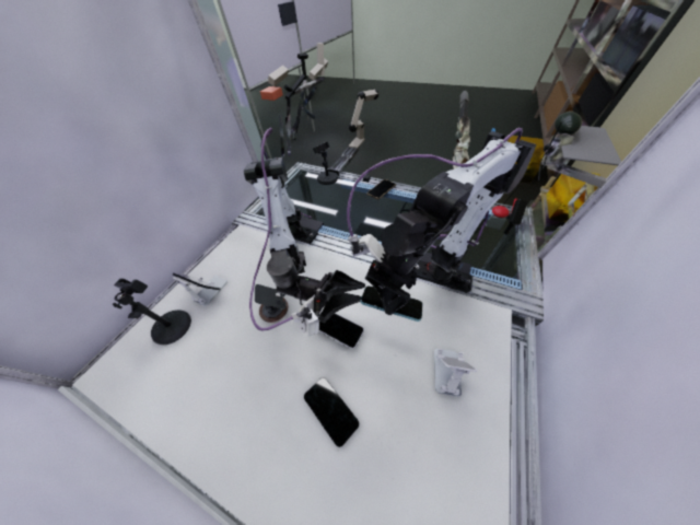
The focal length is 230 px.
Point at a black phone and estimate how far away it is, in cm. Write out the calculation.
Location: (327, 398)
Opposite edges: (319, 420), (344, 402)
Apparent size = sqrt((344 - 319)**2 + (420 - 402)**2) = 31 px
Physical size ~ 7.3 cm
Depth = focal length * physical size / apparent size = 230 * 7.3 / 31 = 54.2 cm
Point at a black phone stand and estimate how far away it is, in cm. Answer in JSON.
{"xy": [173, 330], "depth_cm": 71.6}
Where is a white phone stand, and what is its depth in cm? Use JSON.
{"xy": [447, 377], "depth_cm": 60.6}
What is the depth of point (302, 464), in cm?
52.1
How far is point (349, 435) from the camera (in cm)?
54.1
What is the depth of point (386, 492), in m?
0.485
